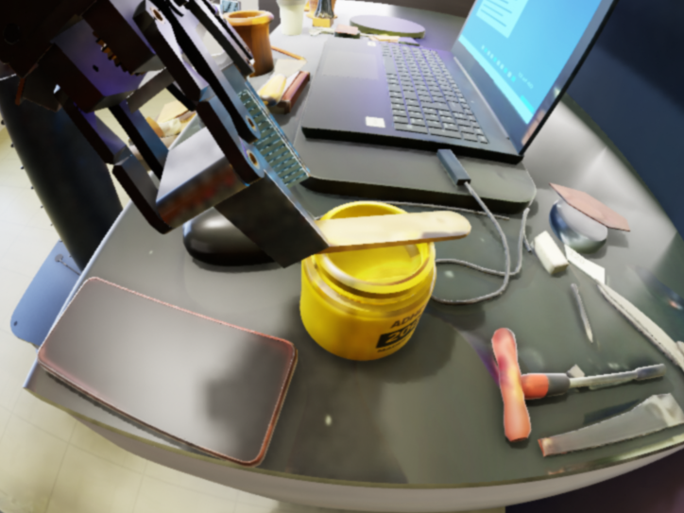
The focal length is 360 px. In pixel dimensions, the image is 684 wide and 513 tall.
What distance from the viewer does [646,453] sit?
180 millimetres

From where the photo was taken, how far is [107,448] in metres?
0.74

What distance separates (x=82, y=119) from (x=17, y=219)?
6.093ft

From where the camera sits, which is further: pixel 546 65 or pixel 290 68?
pixel 290 68

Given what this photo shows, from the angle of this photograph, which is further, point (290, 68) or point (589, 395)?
point (290, 68)

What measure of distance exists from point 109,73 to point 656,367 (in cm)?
38.5

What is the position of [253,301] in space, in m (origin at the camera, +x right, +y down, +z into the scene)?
(-0.061, 0.032, 0.249)

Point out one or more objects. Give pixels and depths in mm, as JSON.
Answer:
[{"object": "wooden stick", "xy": [443, 224], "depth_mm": 209}, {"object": "black laptop", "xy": [511, 25], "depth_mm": 387}, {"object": "phone", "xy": [173, 350], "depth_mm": 203}]

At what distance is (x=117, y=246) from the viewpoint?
26.7 centimetres

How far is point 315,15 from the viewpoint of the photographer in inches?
29.42

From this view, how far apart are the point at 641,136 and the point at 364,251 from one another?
21.98 inches

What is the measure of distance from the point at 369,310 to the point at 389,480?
10.0 centimetres

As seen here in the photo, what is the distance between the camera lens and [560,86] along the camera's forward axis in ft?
0.95

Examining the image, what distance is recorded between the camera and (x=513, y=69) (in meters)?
0.38

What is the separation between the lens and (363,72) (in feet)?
1.52

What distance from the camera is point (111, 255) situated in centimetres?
26.0

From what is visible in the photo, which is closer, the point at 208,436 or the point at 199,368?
the point at 208,436

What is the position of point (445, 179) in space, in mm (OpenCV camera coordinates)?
(99, -71, 332)
